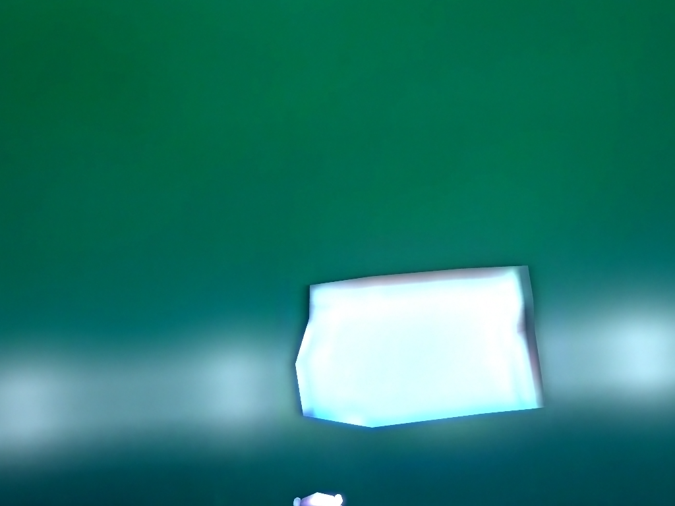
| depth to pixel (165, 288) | 14.9 cm |
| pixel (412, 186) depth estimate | 15.2 cm |
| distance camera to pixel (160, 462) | 14.6 cm |
